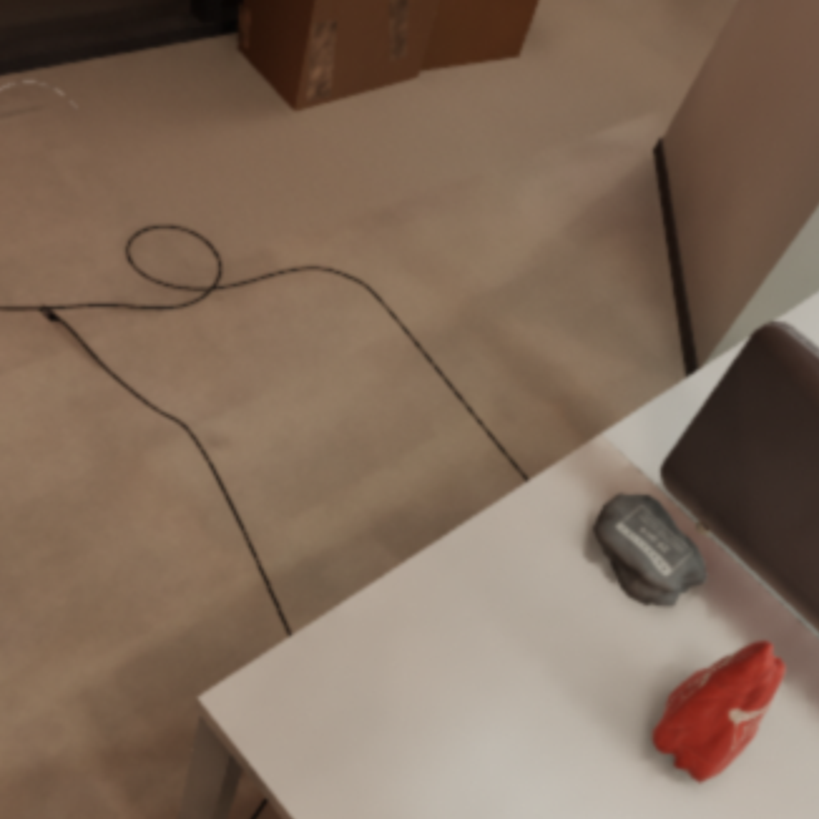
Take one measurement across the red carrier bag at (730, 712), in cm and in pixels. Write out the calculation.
Real size ≈ 9.4 cm
Opposite edges: (693, 675), (753, 735)
Size in the image = √((753 - 693)² + (735 - 675)²) = 85 px
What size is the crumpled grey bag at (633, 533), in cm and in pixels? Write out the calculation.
Real size ≈ 15.6 cm
Opposite edges: (608, 500), (679, 595)
Size in the image = √((679 - 608)² + (595 - 500)²) = 119 px
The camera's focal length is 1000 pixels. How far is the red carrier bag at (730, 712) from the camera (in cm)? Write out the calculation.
Distance = focal length × real size / size in the image = 1000 × 9.4 / 85 = 110.6 cm
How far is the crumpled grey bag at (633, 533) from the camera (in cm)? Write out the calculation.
Distance = focal length × real size / size in the image = 1000 × 15.6 / 119 = 131.1 cm
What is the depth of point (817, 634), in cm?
134.1
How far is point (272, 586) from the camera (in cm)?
199.1
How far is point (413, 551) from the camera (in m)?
2.145
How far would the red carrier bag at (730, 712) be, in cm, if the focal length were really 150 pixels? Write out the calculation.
Distance = focal length × real size / size in the image = 150 × 9.4 / 85 = 16.6 cm
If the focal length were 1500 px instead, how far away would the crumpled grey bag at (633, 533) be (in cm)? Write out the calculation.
Distance = focal length × real size / size in the image = 1500 × 15.6 / 119 = 196.6 cm
